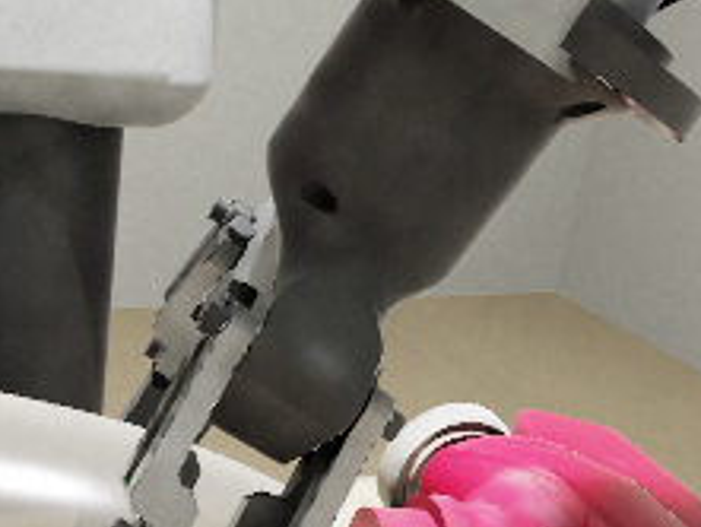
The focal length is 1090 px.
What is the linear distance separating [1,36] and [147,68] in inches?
2.92

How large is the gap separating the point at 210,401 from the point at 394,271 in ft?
0.151

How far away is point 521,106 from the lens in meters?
0.209

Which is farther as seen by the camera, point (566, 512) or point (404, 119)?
point (566, 512)

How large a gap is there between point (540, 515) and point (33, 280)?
1.157 ft

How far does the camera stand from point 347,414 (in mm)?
200

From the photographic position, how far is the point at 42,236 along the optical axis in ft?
1.928

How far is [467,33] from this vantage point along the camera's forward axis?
200mm

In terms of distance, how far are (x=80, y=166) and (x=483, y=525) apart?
1.130 ft

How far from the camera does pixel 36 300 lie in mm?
597

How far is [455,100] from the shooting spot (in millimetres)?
206

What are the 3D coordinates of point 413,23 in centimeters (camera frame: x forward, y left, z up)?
(20.7, -1.2, 4.4)

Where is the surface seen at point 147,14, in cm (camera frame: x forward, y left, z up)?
(55.3, 10.3, 12.6)

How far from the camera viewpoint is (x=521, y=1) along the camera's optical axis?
0.622ft

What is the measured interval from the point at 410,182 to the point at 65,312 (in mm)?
440

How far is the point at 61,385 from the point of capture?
62.6cm

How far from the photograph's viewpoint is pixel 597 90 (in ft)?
0.671

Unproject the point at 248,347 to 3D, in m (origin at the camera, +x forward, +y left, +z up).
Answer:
(0.196, 0.018, -0.015)

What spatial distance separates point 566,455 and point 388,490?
0.211ft
